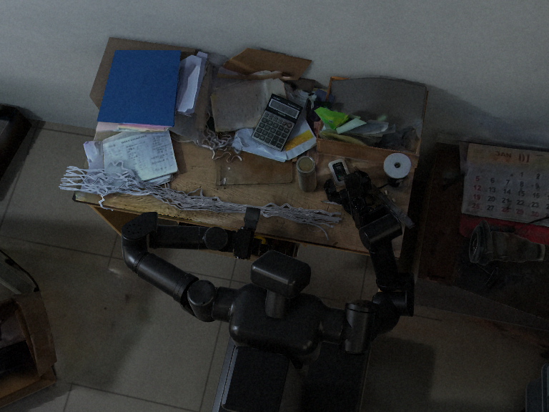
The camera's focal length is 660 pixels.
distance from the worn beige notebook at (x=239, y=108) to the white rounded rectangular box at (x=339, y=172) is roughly 45cm
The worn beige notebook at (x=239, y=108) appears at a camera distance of 247cm.
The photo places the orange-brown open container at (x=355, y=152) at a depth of 233cm.
